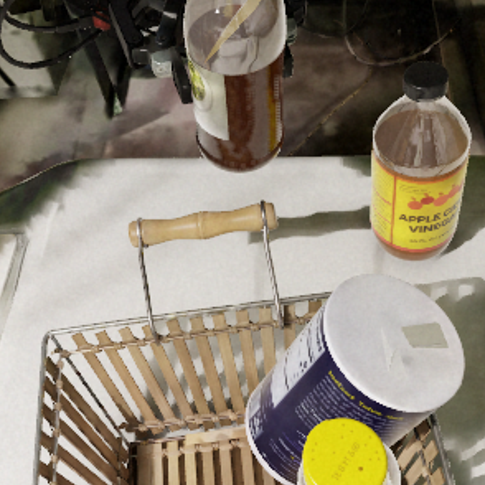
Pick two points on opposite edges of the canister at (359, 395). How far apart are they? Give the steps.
Physical span ≈ 7.9 cm
Edge pixels: (299, 335), (401, 437)
Span in pixels = √((401 - 299)² + (437 - 335)²) = 144 px
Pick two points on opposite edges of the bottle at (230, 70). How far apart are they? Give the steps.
Physical span ≈ 6.1 cm
Edge pixels: (190, 70), (283, 70)
Span in pixels = 283 - 190 = 93 px
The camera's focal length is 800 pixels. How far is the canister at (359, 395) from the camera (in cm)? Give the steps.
Depth = focal length · physical span / span in pixels = 800 · 7.9 / 144 = 43.9 cm
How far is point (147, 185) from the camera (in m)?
0.778
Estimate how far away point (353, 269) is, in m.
0.678
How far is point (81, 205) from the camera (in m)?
0.775
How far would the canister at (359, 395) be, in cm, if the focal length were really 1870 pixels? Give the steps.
Depth = focal length · physical span / span in pixels = 1870 · 7.9 / 144 = 102.6 cm
